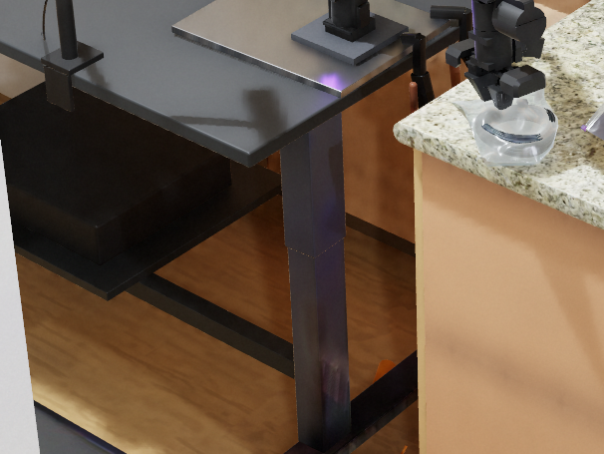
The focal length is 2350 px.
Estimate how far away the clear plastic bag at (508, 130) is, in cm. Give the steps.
Actual span ≈ 13.0 cm
Edge pixels: (473, 135), (558, 124)
Span in the image = √((558 − 473)² + (135 − 124)²) = 86 px
Distance = focal length × actual span / span in the image = 2350 × 13.0 / 86 = 355.2 cm
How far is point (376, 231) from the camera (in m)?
4.929
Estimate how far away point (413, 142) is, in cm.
369.4
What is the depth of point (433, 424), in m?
4.005
